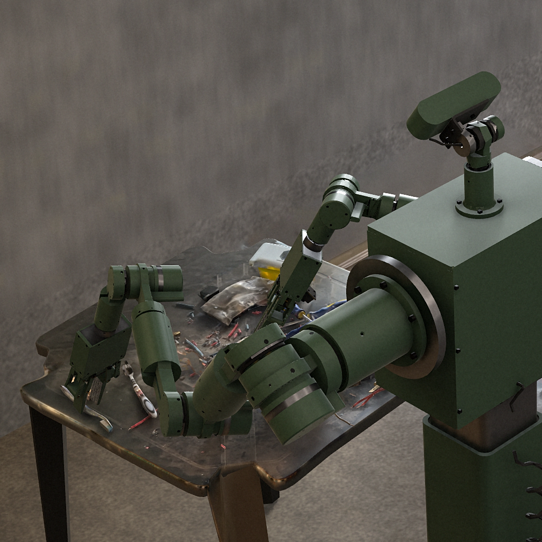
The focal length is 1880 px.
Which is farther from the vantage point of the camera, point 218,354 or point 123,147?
point 123,147

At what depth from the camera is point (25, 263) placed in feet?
14.275

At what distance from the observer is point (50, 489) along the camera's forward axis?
3.627 metres

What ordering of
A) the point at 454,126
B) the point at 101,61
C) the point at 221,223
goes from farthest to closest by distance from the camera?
the point at 221,223 > the point at 101,61 > the point at 454,126

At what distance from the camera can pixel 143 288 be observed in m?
3.065

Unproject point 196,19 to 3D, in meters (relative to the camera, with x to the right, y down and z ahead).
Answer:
(-0.175, -0.592, 4.433)

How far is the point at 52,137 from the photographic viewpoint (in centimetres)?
427.0

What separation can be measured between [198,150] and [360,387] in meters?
1.358

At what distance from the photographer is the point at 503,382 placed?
2823mm

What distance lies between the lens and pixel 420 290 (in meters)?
2.655

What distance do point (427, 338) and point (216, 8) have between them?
6.401 feet

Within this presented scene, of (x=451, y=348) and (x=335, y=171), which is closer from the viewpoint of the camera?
(x=451, y=348)

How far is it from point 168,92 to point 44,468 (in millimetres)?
1193

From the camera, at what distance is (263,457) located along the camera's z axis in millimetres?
3222

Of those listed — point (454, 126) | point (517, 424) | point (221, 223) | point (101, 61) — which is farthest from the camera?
point (221, 223)

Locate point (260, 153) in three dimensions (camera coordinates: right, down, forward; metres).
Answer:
(-0.027, -0.296, 4.738)

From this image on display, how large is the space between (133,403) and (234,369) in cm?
80.9

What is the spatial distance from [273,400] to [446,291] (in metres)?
0.302

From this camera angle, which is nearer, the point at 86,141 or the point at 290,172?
the point at 86,141

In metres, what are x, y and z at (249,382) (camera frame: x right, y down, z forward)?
(-0.029, 0.153, 2.591)

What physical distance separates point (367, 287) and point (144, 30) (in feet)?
5.782

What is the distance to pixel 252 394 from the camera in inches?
101.87

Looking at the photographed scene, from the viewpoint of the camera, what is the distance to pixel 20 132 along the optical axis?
4.203 m
